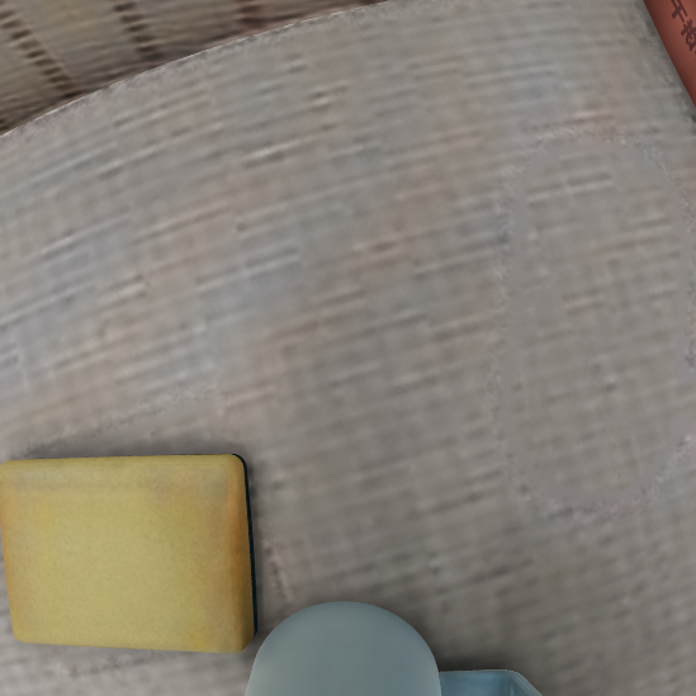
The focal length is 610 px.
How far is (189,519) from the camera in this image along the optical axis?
7.72 inches

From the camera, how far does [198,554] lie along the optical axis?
195 millimetres

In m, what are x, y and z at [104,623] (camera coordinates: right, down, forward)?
(-0.090, 0.097, 0.192)

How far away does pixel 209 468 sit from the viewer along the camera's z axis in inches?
7.91

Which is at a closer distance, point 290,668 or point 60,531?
point 290,668

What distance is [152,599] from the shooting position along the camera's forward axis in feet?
0.631

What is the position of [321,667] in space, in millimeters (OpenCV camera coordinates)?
(-8, 91, 157)

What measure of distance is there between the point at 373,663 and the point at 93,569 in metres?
0.106

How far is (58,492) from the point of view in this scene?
0.198m

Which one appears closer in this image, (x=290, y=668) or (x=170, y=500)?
(x=290, y=668)

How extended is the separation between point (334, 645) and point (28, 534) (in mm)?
120

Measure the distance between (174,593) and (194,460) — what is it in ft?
0.156

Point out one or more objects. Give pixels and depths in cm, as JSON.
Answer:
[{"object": "yellow sponge", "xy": [65, 585], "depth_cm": 19.4}]

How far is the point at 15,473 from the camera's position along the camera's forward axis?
20.2cm

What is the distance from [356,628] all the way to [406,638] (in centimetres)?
2.1

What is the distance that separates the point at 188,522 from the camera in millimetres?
196

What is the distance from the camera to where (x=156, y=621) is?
0.627 ft
